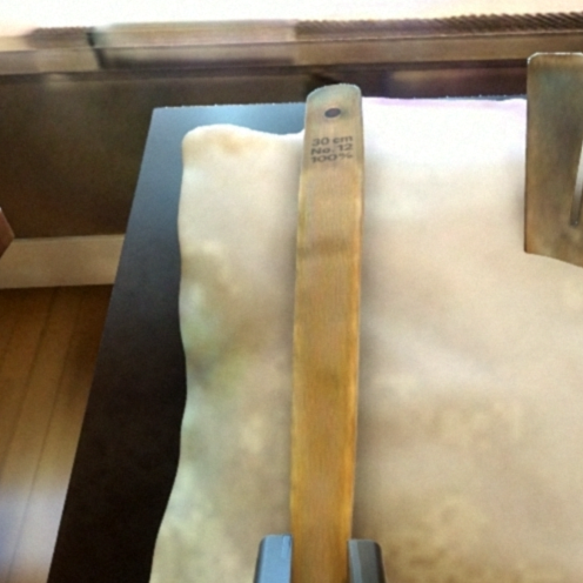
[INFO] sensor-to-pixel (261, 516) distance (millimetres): 170
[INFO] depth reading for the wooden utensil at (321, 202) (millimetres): 207
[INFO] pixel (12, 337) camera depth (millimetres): 1196
